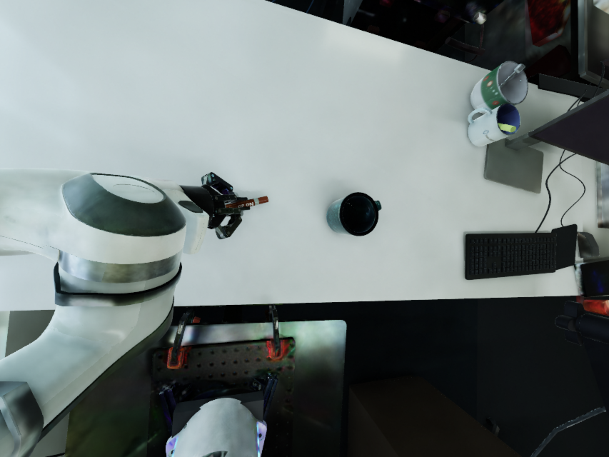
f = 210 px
Q1. Which of the two, the white mug at (479, 132) or the spot at pixel (416, 11), is further from the camera?
A1. The spot at pixel (416, 11) sits farther back.

Q2. Which of the two, the dark teal cup at (359, 216) or the keyboard at (527, 250), is further from the camera?
A2. The keyboard sits farther back.

Q3. Which of the two, the spot at pixel (99, 398) or the spot at pixel (28, 435), is further from the camera?
A3. The spot at pixel (99, 398) sits farther back.

Q4. Which of the two, the spot at pixel (195, 387) or the spot at pixel (258, 96), is further from the camera?
A4. The spot at pixel (258, 96) sits farther back.

Q5. Which of the two, the spot at pixel (339, 52) or the spot at pixel (127, 0), is further from the camera?
A5. The spot at pixel (339, 52) sits farther back.

